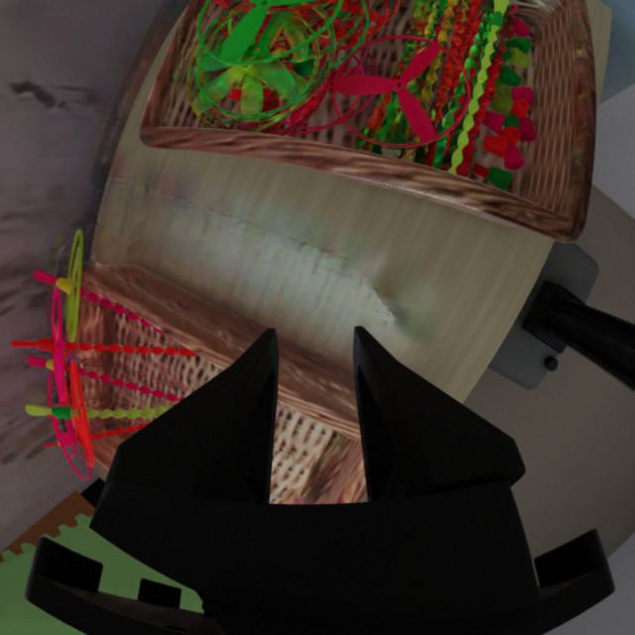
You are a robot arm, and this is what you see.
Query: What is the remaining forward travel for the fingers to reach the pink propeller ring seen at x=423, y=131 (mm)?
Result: 180mm.
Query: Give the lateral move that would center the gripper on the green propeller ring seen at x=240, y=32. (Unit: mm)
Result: Left: 58mm.
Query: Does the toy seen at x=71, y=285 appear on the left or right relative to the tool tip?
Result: Left.
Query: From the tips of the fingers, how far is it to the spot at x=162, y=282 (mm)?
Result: 302mm.
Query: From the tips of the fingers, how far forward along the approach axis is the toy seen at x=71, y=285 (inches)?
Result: 5.9in.
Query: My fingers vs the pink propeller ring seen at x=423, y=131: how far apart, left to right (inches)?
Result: Right: 3.6in.
